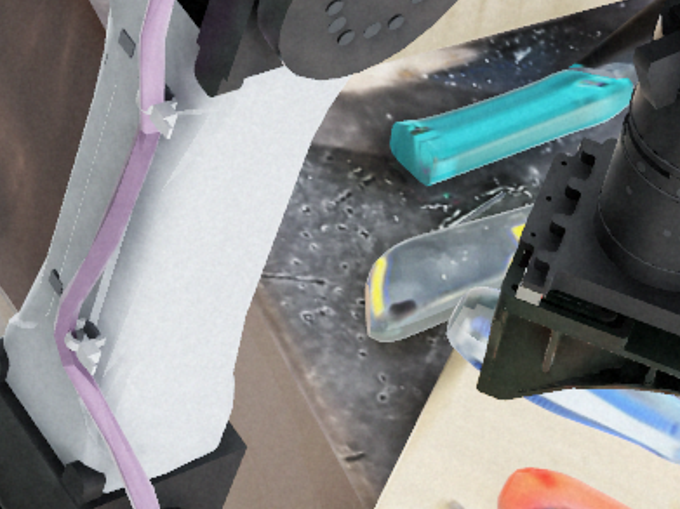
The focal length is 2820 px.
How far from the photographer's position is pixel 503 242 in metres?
1.18

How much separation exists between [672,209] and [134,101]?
0.28m

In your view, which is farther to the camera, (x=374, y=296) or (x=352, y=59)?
(x=374, y=296)

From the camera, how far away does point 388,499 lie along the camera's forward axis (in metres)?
1.08

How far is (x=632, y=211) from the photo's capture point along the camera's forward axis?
999 mm

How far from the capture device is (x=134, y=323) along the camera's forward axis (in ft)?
2.68

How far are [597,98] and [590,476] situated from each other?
8.08 inches

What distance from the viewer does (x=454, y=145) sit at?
120.9 cm

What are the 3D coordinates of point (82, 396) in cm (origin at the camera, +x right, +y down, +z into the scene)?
(-7.6, 4.2, 83.6)

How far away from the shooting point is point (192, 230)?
0.79 meters

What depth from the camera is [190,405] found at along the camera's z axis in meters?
0.86

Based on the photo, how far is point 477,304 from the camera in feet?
3.59

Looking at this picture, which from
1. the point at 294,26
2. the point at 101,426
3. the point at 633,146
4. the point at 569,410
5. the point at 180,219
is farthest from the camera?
the point at 569,410

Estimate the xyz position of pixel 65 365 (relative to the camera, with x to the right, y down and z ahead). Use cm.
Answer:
(-8.1, 3.3, 83.3)

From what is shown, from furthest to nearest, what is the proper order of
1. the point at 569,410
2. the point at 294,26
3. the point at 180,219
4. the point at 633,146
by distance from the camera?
1. the point at 569,410
2. the point at 633,146
3. the point at 180,219
4. the point at 294,26

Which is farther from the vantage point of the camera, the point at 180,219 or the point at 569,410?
the point at 569,410

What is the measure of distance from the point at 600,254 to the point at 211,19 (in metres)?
0.34

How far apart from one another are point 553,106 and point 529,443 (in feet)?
0.60

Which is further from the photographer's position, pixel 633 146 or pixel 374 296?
pixel 374 296

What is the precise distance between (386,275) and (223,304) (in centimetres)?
32.5

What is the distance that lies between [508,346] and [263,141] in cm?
32.2

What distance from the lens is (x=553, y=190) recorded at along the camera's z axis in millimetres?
1048

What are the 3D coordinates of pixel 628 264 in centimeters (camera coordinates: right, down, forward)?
(10.4, 0.4, 101.5)
